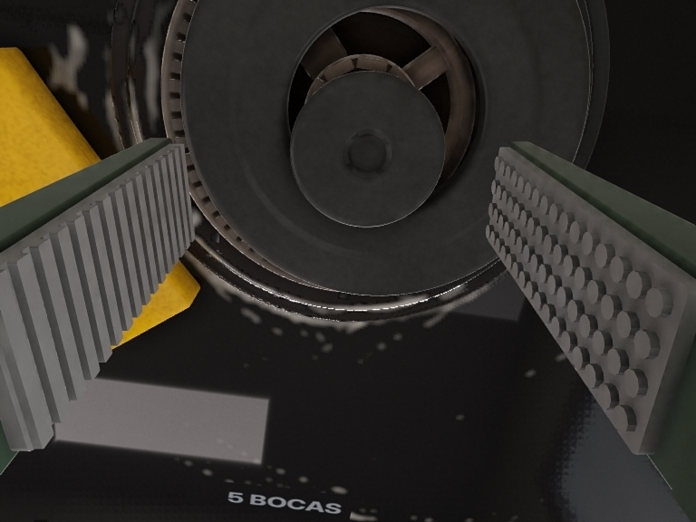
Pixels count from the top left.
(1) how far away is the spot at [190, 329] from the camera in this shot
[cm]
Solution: ~24.6 centimeters
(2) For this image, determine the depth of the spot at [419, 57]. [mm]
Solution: ~178 millimeters
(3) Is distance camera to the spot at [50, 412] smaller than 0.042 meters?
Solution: no
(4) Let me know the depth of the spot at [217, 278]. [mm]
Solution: ~235 millimeters
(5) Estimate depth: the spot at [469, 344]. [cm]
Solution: ~25.0 centimeters
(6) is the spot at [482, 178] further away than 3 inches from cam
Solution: yes
